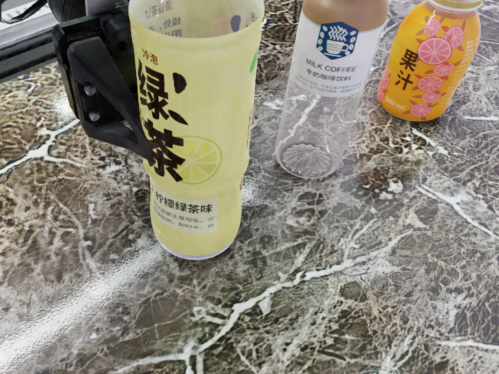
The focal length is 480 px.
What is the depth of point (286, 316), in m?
0.303
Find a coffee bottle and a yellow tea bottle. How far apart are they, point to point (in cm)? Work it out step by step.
Coffee bottle: pixel (342, 7), depth ≈ 28.1 cm
Yellow tea bottle: pixel (185, 59), depth ≈ 20.8 cm
Offset in the image plane ≈ 10.6 cm
Depth offset = 28.1 − 20.8 = 7.3 cm
Total distance = √(offset in the image plane² + depth offset²) = √(10.6² + 7.3²) = 12.9 cm
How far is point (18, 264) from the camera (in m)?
0.329
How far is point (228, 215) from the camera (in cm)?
30.2
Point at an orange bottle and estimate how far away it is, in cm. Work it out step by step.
Pixel: (449, 19)
Edges: (400, 25), (471, 61)
Span in the image = √((471 − 400)² + (61 − 25)²) = 80 px
Actual span ≈ 6.3 cm
Distance from the camera = focal length × actual span ÷ span in the image = 480 × 6.3 ÷ 80 = 37.8 cm
